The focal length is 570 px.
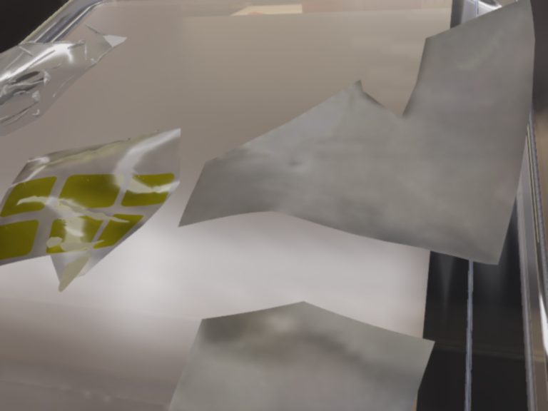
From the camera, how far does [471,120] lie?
0.561ft

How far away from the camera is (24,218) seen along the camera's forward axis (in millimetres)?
172

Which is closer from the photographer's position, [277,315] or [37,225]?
[277,315]

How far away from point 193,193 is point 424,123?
7.7 cm

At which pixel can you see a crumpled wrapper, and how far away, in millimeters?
(50,66), 233 millimeters

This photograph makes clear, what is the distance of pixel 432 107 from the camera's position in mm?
183

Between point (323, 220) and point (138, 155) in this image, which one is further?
point (138, 155)

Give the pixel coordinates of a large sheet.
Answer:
(437, 144)

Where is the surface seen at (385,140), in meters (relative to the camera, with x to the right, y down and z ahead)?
(0.036, -0.021, 0.181)

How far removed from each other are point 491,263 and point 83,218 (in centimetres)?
11.6

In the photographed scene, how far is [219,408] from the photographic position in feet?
0.394

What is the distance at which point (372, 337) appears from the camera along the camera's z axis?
0.126 m

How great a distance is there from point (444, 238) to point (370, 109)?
0.064 m

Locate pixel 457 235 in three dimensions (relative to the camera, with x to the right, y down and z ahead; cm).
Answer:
(4.8, 0.8, 14.9)

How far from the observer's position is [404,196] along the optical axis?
15.9 centimetres

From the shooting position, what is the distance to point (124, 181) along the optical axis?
0.183 m

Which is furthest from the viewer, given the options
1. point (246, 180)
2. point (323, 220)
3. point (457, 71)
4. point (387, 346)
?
point (457, 71)

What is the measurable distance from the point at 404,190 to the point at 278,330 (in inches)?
2.22

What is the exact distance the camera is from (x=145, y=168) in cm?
18.6
